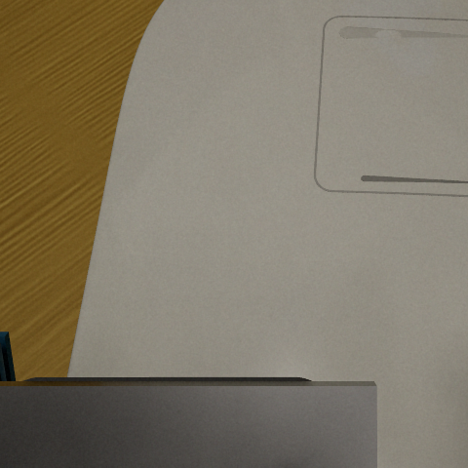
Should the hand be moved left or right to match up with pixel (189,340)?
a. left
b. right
a.

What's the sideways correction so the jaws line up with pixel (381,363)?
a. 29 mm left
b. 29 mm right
b.

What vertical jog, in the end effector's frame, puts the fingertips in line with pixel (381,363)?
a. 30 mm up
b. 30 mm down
b.

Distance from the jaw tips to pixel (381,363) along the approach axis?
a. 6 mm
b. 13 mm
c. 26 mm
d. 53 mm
d.

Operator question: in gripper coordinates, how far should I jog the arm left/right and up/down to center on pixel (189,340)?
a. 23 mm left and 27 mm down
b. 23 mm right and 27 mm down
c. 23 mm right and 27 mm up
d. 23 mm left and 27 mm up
a.

